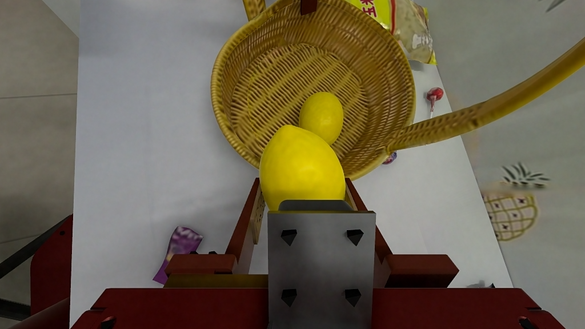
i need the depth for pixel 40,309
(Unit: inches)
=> Looks like 21.1 in.
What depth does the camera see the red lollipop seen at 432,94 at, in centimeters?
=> Looks like 34.8 cm.
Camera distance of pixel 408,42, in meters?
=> That's 0.325 m.
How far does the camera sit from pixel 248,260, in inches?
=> Looks like 4.0 in.
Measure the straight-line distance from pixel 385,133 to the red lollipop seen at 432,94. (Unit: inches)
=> Somewhere around 6.8 in.
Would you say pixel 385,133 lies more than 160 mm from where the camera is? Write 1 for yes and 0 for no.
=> 1
